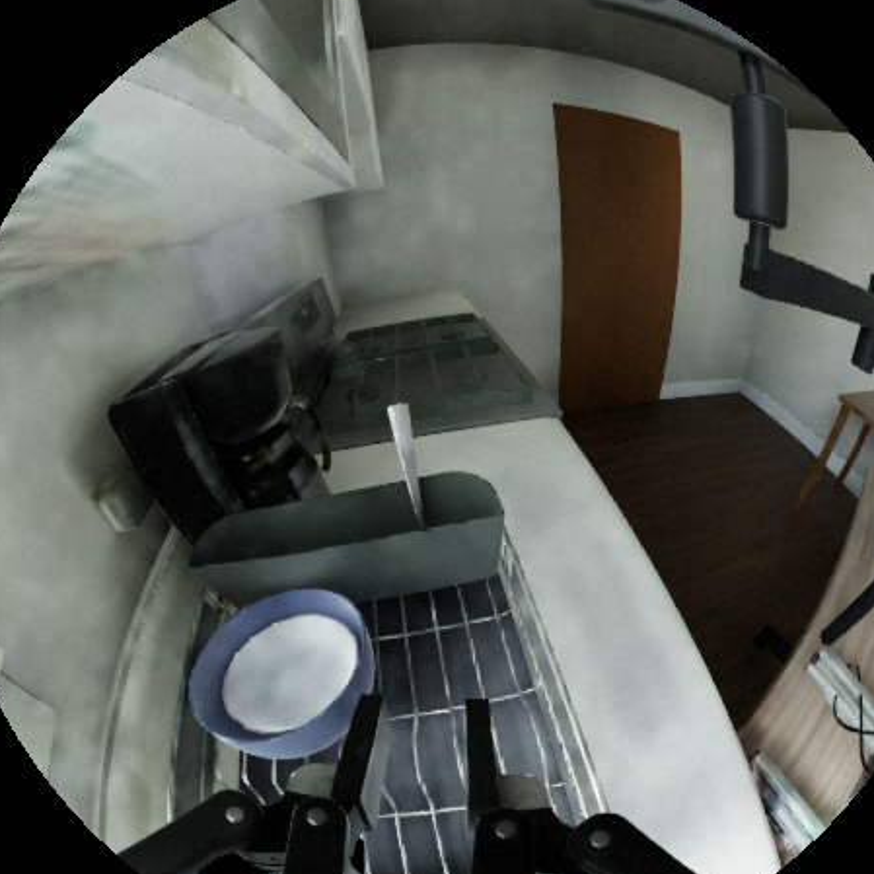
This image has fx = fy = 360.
fingertip offset to the surface at (139, 501) = left: 35 centimeters, up: 0 centimeters and forward: 20 centimeters
the blue bowl @ (228, 641) offset left or right of the gripper = left: 21 centimeters
claw tip to the dish rack cutlery holder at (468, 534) distance = 21 centimeters
the black coffee maker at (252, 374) from gripper fingertips = 32 centimeters
distance from fingertips to the dish rack @ (555, 699) = 19 centimeters
closest to claw, the surface at (265, 454) or the surface at (152, 621) = the surface at (265, 454)
